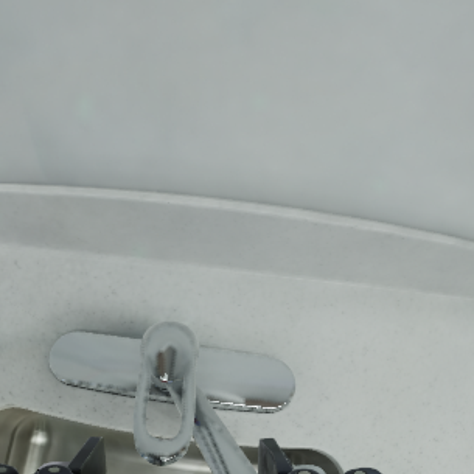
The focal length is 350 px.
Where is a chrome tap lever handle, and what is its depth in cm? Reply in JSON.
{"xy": [176, 359], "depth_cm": 24.6}
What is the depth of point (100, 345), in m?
0.340
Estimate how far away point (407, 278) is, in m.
0.388
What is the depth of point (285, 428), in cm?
31.0
